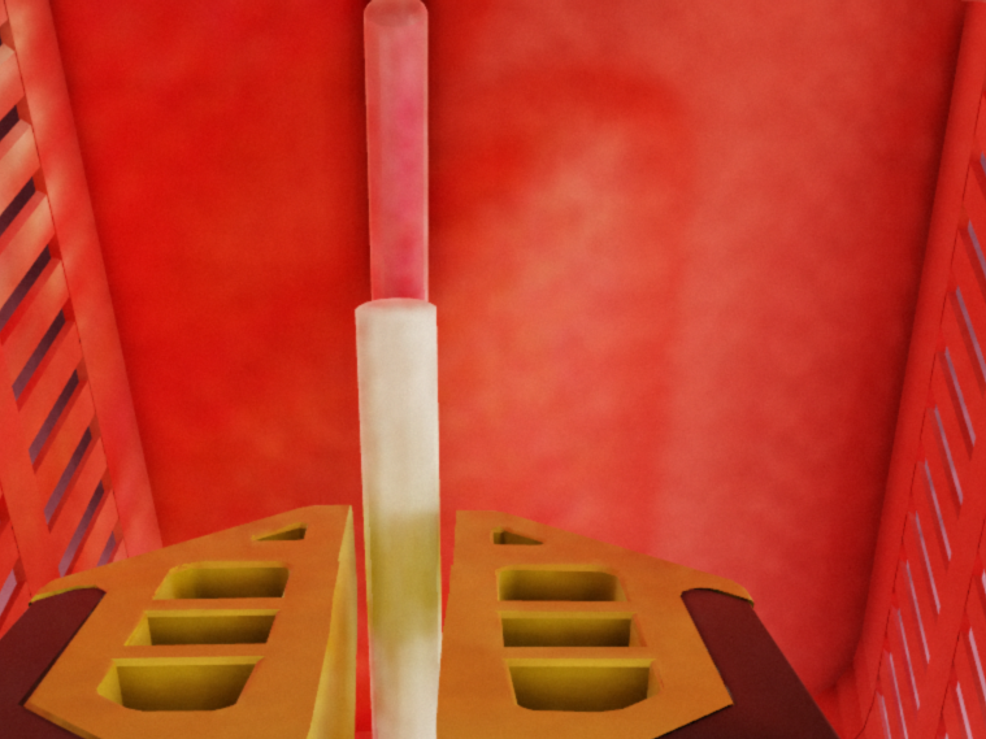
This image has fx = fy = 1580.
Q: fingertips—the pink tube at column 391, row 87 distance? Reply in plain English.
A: The distance separating the pink tube at column 391, row 87 from the fingertips is 5.2cm.
